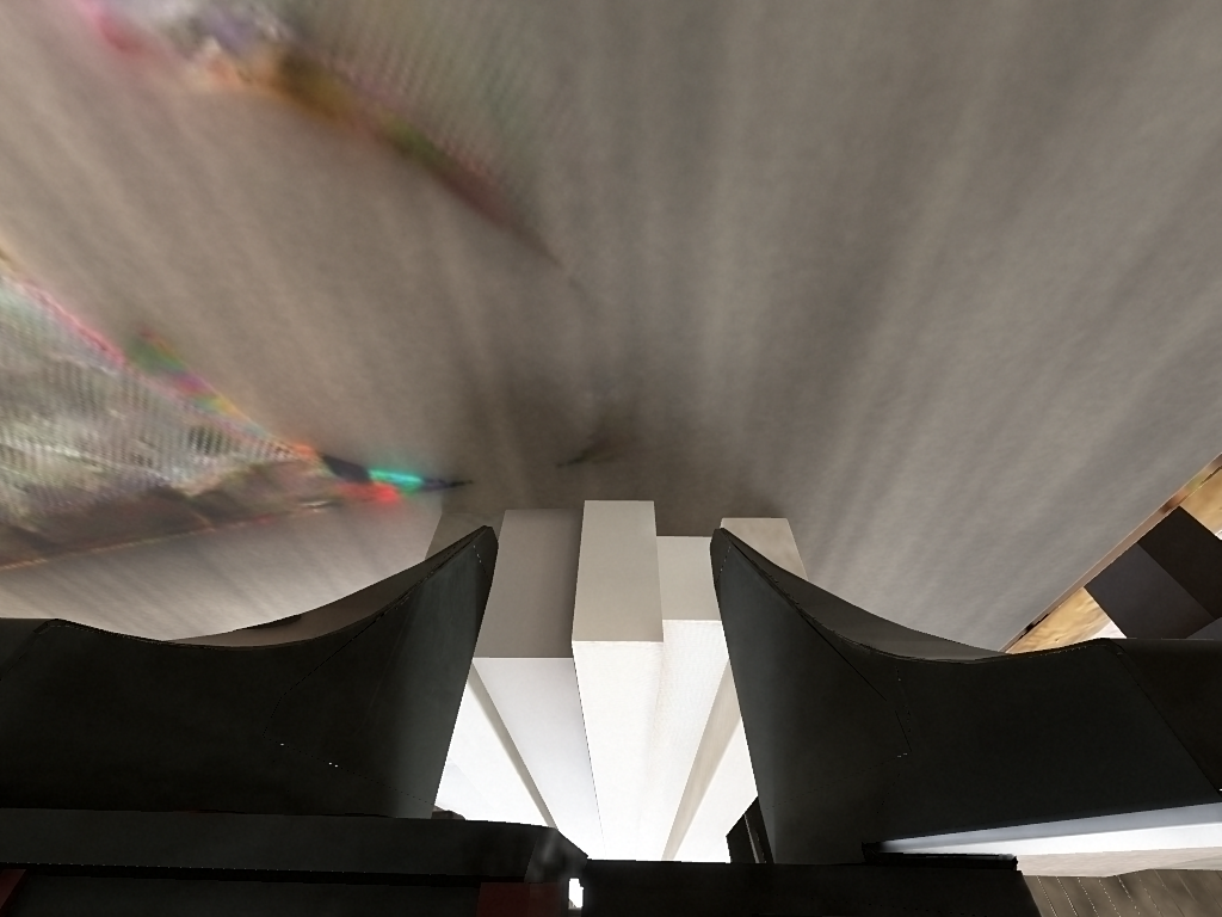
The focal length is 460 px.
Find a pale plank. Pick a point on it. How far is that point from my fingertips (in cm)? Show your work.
Where the fingertips would meet: at (601, 523), depth ~ 14.3 cm
Pale plank: at (617, 570), depth ~ 14.1 cm
Ahead = object depth - fingertip depth = 14.1 - 14.3 = -0.2 cm
Right of the fingertips ~ 0.5 cm
Down from the fingertips ~ 1.4 cm
Distance = sqrt(ahead**2 + right**2 + down**2) = sqrt((-0.2)**2 + 0.5**2 + 1.4**2) = 1.5 cm
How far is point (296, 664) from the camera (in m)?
0.061
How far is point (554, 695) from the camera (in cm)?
14.8
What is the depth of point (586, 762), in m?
0.198
